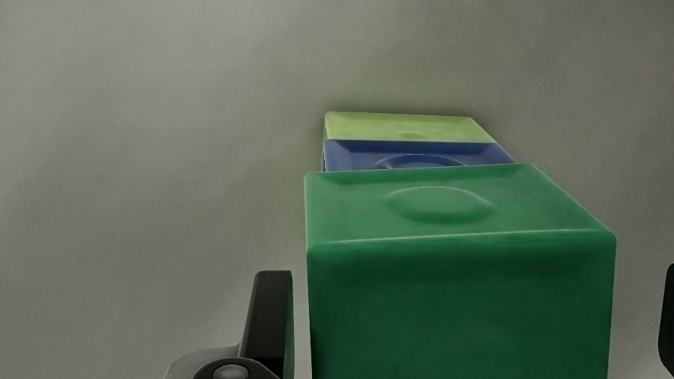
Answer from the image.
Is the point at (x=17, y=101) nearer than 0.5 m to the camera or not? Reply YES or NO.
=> YES
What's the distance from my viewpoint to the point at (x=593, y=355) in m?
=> about 0.15 m
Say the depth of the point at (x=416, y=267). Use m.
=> about 0.14 m
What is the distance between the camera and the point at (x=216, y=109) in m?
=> about 0.29 m
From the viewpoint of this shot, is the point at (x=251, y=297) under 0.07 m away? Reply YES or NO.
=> NO
